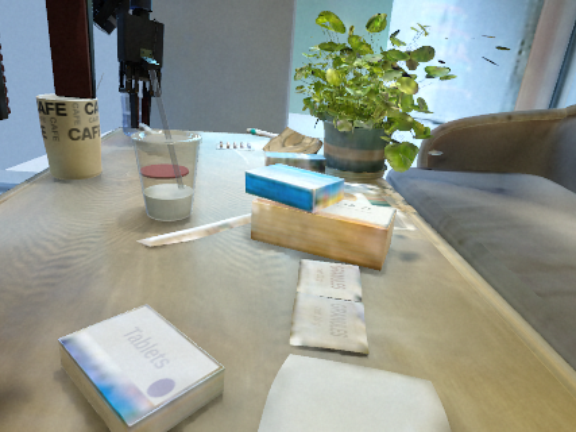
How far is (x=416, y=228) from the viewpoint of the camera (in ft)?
1.870

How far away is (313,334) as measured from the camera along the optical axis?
1.076 feet

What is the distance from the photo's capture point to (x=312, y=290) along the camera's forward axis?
1.280 feet

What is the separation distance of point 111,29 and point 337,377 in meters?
1.163

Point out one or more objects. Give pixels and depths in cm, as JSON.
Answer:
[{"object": "white sachet", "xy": [332, 278], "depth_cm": 41.4}, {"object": "flat box", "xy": [154, 365], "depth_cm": 25.9}, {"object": "green potted plant", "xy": [356, 115], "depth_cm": 73.2}, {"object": "mug", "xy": [60, 120], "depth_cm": 61.2}, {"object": "clear plastic cup", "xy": [163, 182], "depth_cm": 50.2}]

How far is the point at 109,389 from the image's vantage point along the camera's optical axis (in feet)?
0.776

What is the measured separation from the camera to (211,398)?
10.32 inches

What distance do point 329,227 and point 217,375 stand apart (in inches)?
9.11

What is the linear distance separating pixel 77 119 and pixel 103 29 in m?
0.614

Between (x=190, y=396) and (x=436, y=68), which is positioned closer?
(x=190, y=396)

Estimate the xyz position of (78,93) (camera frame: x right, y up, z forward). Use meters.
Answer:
(-0.129, 0.075, 0.243)

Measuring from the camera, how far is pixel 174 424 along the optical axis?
242 millimetres

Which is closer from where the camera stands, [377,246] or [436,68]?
[377,246]

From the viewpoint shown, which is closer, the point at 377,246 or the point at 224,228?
the point at 377,246

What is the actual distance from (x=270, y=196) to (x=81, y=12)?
28.8 centimetres

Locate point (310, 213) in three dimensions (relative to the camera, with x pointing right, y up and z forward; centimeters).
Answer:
(2.6, 0.2, 45.4)

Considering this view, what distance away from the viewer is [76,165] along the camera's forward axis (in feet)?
2.121

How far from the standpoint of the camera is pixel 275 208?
468mm
